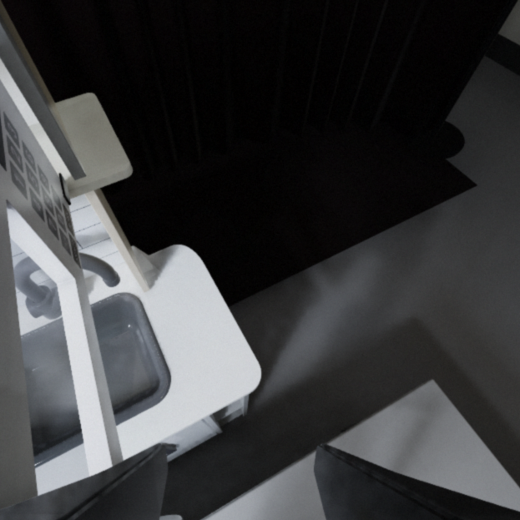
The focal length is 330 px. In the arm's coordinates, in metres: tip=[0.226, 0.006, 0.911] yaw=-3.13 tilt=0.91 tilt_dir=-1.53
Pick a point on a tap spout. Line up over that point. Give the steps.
Tap spout: pixel (99, 266)
Spot straight below the gripper: (242, 455)
Gap right in the picture ≈ -0.175 m
Gap up in the picture ≈ 0.207 m
Picture right, in the arm's axes = (cos(yaw), sin(yaw)) = (cos(-3.13), sin(-3.13)) = (-1.000, -0.012)
Picture up, in the arm's axes = (-sin(yaw), cos(yaw)) = (0.012, -1.000)
Move = gap right * picture right + gap up * picture up = -0.175 * (-1.000, -0.012) + 0.207 * (0.012, -1.000) = (0.177, -0.205) m
Target = tip + move = (0.226, 0.006) + (0.177, -0.205) = (0.403, -0.199) m
Length of the move = sqrt(0.177^2 + (-0.205)^2) = 0.271 m
Lined up to begin with (within 0.02 m)? 0.271 >= 0.02, so no
